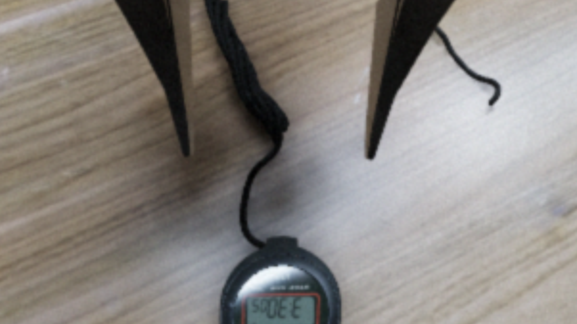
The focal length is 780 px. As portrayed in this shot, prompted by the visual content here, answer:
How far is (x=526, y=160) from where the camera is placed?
0.422m

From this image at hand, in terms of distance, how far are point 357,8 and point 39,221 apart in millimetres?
205

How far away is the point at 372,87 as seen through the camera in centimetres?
32.7

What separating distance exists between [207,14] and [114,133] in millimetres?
83

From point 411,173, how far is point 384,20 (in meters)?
0.132

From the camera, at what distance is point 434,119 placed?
0.429 metres

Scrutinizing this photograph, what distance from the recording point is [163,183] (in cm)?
41.6

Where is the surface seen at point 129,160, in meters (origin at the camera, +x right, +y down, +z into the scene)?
(-0.081, -0.002, 0.419)

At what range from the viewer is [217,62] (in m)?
0.437

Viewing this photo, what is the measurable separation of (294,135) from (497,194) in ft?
0.380

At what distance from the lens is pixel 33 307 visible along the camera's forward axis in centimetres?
39.7

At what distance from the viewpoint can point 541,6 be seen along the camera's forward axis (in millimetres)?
452

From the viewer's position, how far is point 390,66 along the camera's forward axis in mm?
295

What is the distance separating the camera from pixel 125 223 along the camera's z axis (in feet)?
1.343

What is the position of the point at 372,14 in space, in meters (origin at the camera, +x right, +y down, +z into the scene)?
(0.049, -0.086, 0.448)

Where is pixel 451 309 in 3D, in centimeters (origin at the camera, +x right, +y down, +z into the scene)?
(8.4, 7.6, 39.8)
